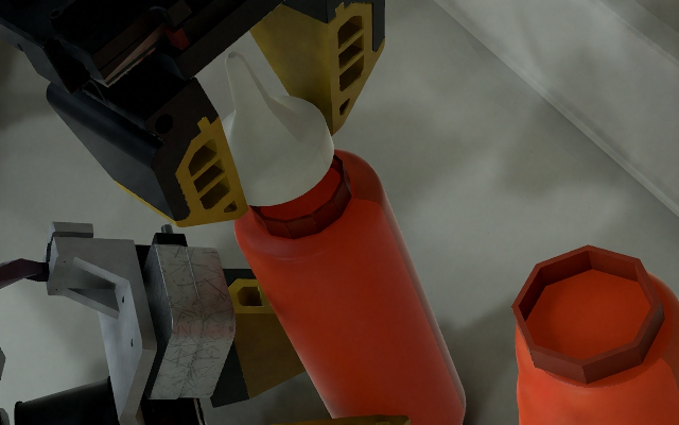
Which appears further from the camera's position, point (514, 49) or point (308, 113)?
point (514, 49)

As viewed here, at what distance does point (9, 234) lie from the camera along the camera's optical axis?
2.336 feet

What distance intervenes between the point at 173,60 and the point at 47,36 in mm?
38

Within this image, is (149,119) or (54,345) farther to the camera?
(54,345)

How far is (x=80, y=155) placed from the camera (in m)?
0.737

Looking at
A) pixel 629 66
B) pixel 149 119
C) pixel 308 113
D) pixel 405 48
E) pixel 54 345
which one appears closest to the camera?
pixel 149 119

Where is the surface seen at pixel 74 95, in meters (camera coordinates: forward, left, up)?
(0.413, 0.080, 0.036)

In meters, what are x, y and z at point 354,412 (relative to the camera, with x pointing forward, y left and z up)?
(0.519, -0.006, -0.076)

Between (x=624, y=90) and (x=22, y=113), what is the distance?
35.6cm

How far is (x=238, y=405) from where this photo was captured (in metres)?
0.599

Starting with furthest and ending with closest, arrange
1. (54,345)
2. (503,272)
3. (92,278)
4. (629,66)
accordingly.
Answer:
1. (54,345)
2. (503,272)
3. (629,66)
4. (92,278)

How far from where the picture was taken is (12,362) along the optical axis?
0.653 m

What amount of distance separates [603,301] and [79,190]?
46.8 centimetres

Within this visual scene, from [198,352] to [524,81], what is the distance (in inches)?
11.19

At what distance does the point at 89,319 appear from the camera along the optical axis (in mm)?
657

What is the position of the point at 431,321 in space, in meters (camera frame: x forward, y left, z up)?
(0.512, -0.035, -0.041)

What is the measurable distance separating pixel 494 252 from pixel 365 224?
0.567 ft

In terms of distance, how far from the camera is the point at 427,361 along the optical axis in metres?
0.512

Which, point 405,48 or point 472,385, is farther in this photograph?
point 405,48

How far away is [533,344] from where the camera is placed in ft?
0.929

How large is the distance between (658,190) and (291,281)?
0.731 ft

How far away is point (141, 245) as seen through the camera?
49.0cm

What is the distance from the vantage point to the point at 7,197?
731 mm
